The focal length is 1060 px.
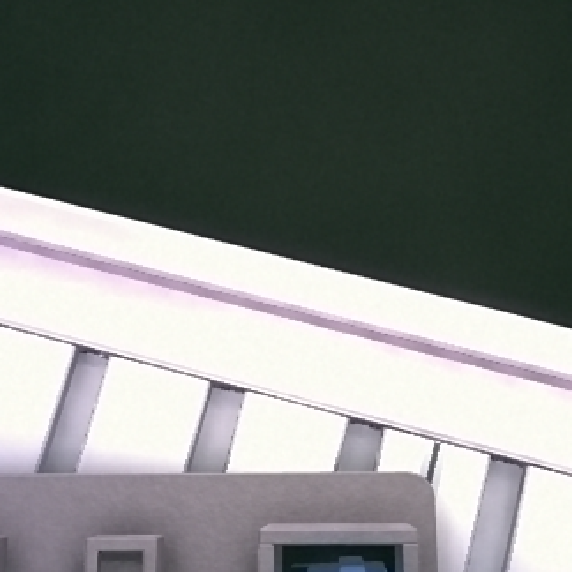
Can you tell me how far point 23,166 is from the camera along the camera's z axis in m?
1.162

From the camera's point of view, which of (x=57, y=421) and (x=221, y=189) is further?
(x=221, y=189)

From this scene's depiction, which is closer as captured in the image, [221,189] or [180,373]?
[180,373]

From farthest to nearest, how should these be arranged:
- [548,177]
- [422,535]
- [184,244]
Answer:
1. [548,177]
2. [184,244]
3. [422,535]

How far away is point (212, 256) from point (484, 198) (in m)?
0.856

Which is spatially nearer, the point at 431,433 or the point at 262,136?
the point at 431,433

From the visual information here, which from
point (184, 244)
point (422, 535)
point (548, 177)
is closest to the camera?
point (422, 535)

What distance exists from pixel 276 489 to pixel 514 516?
65mm

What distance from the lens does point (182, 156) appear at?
3.786 ft

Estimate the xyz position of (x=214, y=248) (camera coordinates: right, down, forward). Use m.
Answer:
(-0.021, -0.011, 0.309)

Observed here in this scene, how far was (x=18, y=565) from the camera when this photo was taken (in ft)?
0.952

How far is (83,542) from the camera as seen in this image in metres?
0.290

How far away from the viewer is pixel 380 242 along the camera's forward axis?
112.6 cm

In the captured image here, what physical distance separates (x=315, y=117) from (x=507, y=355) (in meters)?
0.878

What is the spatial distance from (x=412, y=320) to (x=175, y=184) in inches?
34.24

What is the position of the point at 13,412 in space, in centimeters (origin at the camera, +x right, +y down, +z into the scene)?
(-7.7, 3.5, 30.3)

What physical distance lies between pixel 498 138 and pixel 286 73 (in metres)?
0.242

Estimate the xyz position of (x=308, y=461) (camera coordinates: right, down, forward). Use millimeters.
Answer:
(6, 48, 296)

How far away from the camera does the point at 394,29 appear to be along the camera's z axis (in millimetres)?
1164

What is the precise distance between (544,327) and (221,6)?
3.114 ft

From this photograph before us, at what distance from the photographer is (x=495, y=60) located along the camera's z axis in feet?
3.777

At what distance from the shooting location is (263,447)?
298 millimetres

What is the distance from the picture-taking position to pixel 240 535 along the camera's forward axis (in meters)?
0.289
